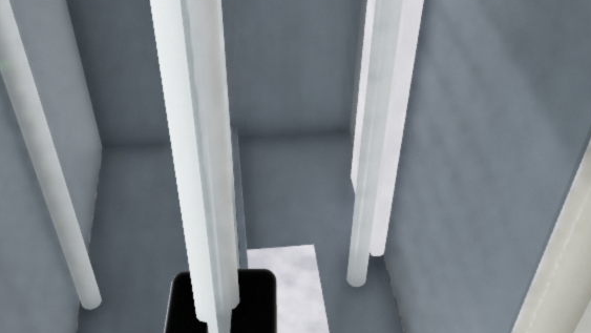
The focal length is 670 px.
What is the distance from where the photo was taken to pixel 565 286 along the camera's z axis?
143 millimetres

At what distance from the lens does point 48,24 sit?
25.7cm

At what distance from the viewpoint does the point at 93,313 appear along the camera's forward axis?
27.1 cm

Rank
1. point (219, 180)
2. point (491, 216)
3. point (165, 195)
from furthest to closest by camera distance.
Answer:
1. point (165, 195)
2. point (491, 216)
3. point (219, 180)

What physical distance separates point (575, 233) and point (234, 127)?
23.4 cm

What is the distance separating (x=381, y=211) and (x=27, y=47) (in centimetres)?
14.6

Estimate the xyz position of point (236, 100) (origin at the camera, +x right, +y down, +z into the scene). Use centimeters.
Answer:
(-2.9, -3.3, 33.5)

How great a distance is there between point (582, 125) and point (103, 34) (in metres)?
0.233

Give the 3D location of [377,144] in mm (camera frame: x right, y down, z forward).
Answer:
(28, -8, 229)

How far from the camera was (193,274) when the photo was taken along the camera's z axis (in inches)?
3.50

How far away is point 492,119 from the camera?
163 mm

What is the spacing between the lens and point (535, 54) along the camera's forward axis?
0.452 ft

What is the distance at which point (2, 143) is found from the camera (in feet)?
0.640

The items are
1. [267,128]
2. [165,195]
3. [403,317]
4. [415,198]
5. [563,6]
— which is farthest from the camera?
[267,128]

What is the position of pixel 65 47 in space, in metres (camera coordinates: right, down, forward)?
(-0.097, -0.050, 0.281)

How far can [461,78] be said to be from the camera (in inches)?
7.18

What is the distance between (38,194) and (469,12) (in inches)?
5.95

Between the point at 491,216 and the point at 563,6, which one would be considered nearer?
the point at 563,6

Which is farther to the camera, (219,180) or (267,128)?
(267,128)

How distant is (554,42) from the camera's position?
5.11 inches

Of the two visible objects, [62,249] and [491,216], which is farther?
[62,249]

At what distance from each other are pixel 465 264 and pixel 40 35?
0.169 m

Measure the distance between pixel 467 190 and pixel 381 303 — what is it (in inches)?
4.18
